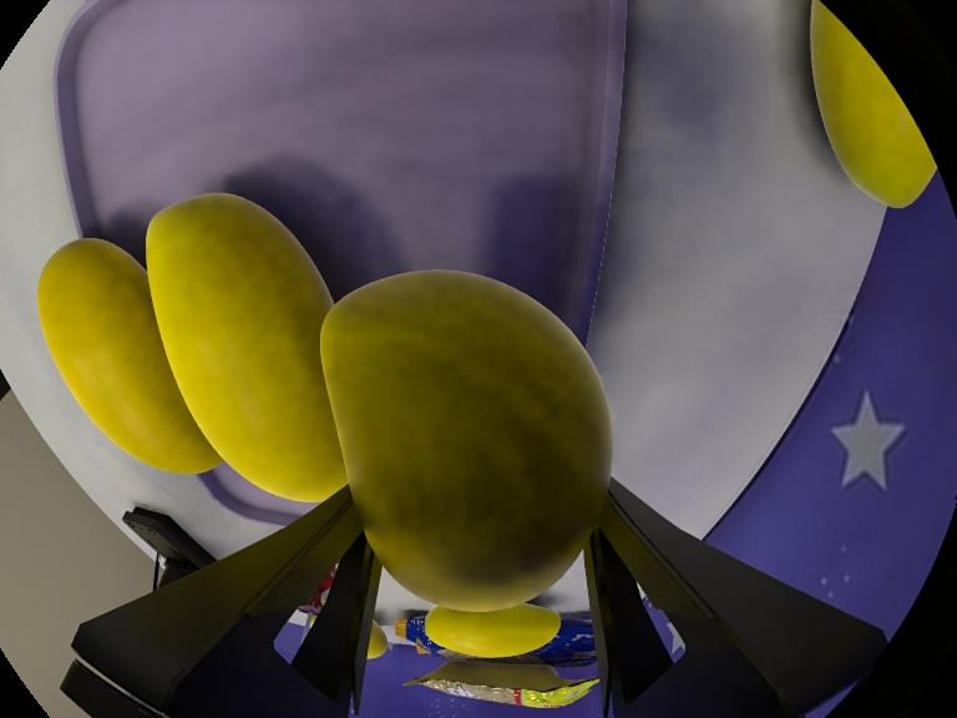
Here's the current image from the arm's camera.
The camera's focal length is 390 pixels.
To line the gripper up with the food bag at <476, 683>, it should move 0.003 meters to the left and 0.338 meters down.
The forward offset of the food bag at <476, 683> from the gripper's fingertips along the approach axis is 0.052 meters.
